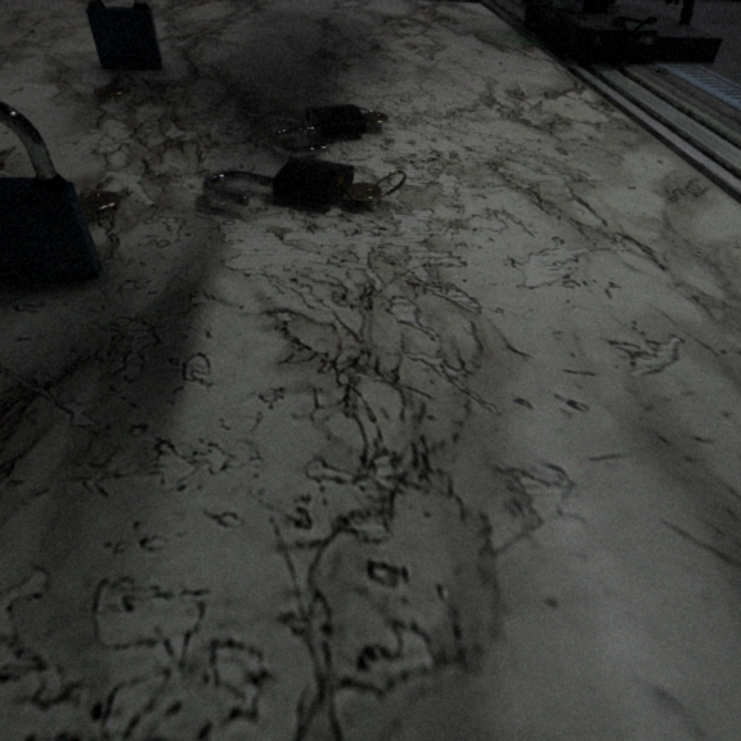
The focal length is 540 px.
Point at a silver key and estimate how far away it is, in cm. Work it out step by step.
Pixel: (355, 191)
Edges: (345, 194), (405, 180)
Span in pixels = √((405 − 345)² + (194 − 180)²) = 62 px
Real span ≈ 3.1 cm
Depth = focal length × real span / span in pixels = 540 × 3.1 / 62 = 27.0 cm
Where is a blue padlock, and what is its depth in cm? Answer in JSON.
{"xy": [39, 218], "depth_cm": 18.2}
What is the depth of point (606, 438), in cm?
15.6
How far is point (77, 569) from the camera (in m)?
0.120
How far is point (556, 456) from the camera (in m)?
0.150
